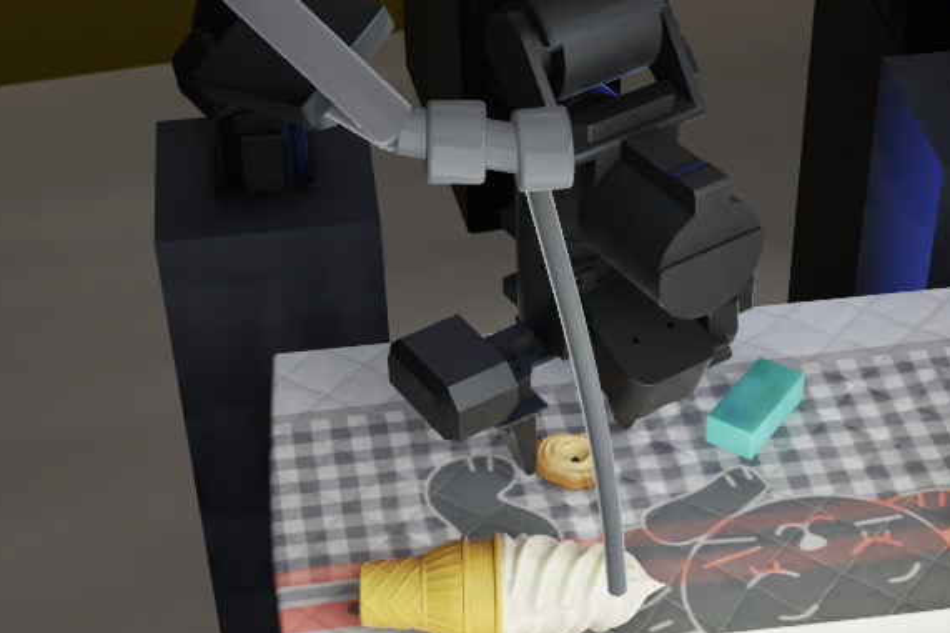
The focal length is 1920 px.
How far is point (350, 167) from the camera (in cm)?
124.4
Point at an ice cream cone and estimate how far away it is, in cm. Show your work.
Position in the image: (475, 577)
Edges: (359, 590), (655, 590)
Apparent size = 655 - 359 = 296 px
True size ≈ 14.0 cm
Distance from the camera = focal length * true size / apparent size = 1920 * 14.0 / 296 = 90.8 cm
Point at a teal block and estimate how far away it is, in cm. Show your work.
Position in the image: (724, 423)
Edges: (732, 388), (778, 427)
Apparent size = sqrt((778 - 732)^2 + (427 - 388)^2) = 60 px
True size ≈ 3.3 cm
Distance from the camera = focal length * true size / apparent size = 1920 * 3.3 / 60 = 105.6 cm
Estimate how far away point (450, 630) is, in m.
0.893
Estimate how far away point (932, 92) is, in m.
1.296
